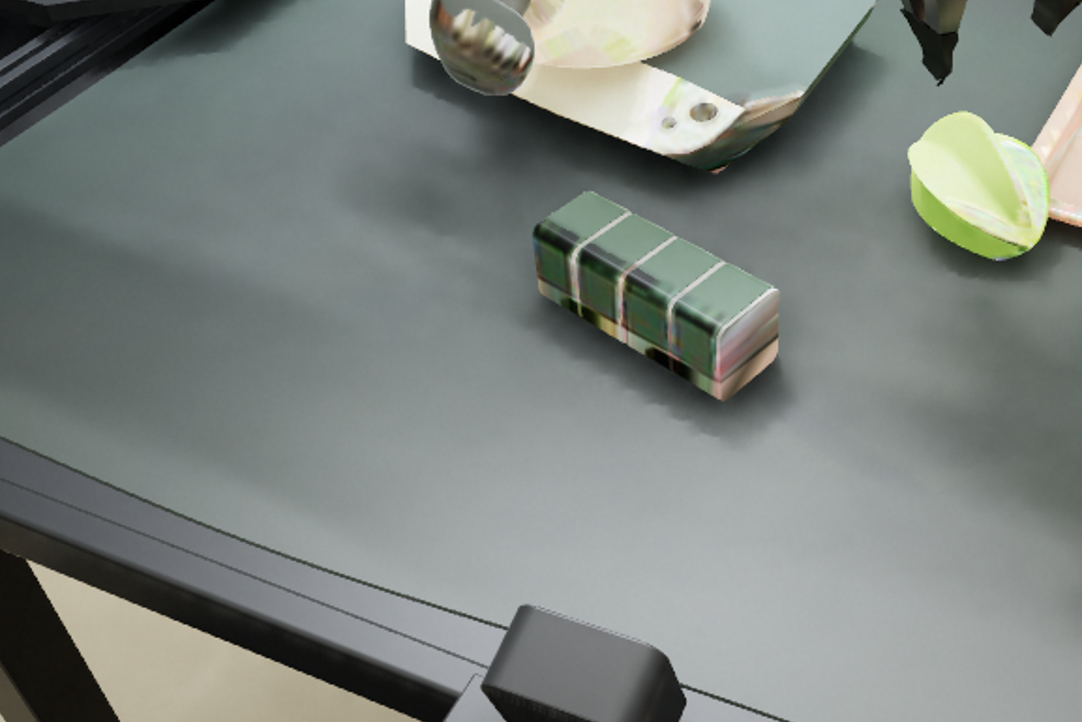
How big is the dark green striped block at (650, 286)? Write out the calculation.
Real size ≈ 10.6 cm
Endpoints: (540, 221), (774, 359)
Apparent size = sqrt((774 - 540)^2 + (359 - 221)^2) = 272 px
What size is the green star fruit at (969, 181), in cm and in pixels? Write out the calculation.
Real size ≈ 6.8 cm
Endpoints: (909, 146), (1044, 225)
Apparent size = sqrt((1044 - 909)^2 + (225 - 146)^2) = 156 px
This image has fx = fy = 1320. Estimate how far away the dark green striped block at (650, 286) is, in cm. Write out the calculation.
Depth = focal length * real size / apparent size = 1320 * 10.6 / 272 = 51.4 cm
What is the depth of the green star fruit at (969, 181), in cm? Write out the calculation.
Depth = focal length * real size / apparent size = 1320 * 6.8 / 156 = 57.5 cm
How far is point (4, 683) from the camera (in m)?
0.92
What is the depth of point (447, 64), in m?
0.55
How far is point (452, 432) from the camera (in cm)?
48.3
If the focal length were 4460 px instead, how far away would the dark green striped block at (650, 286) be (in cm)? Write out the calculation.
Depth = focal length * real size / apparent size = 4460 * 10.6 / 272 = 173.8 cm
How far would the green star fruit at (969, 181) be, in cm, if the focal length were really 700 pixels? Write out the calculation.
Depth = focal length * real size / apparent size = 700 * 6.8 / 156 = 30.5 cm
